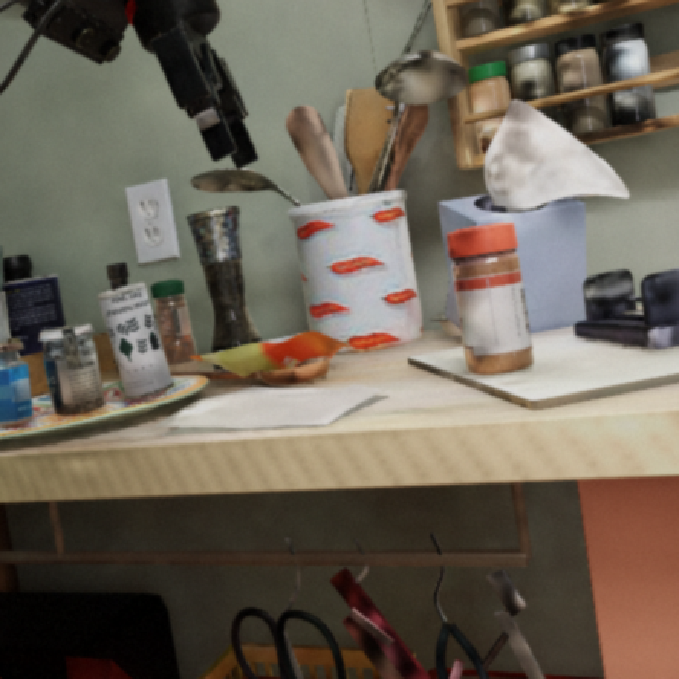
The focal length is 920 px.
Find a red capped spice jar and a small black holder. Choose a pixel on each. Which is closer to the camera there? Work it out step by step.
Red capped spice jar: pixel (474, 283), depth: about 72.7 cm
Small black holder: pixel (606, 297), depth: about 81.7 cm
Comparison: 72.7 < 81.7
Answer: red capped spice jar
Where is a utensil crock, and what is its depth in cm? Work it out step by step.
Location: (335, 277)
Edge pixels: (345, 197), (373, 351)
Apparent size = sqrt((373 - 345)^2 + (351 - 197)^2) = 157 px
Physical size: about 17.7 cm
Distance from the camera = focal length * physical size / apparent size = 920 * 17.7 / 157 = 103.7 cm
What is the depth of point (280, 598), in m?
1.316
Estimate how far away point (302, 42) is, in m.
1.190
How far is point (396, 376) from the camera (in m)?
0.852
